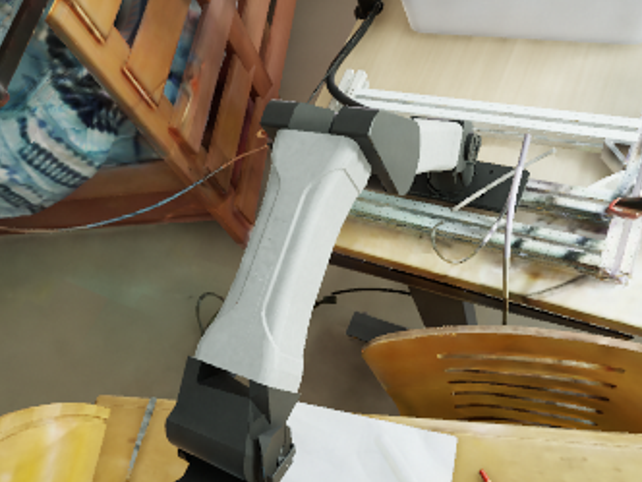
[request] Give the 3D distance separating the spot at column 256, row 30 and the spot at column 204, row 372. Give it in meters. Just the number.
[reply] 1.80
[request] What's the distance from my viewpoint to the spot at column 204, row 372 (meters)? Just the number.
[reply] 0.36
[request] please estimate depth for the spot at column 256, row 30
Give it in meters. Just the number.
[reply] 1.95
[request] From the camera, how far is the spot at column 109, row 364 (meters)? Just the number.
[reply] 1.80
[request] What is the distance between the spot at column 28, row 155 and the spot at column 155, row 227, measured point to point (meters)? Just the number.
[reply] 0.60
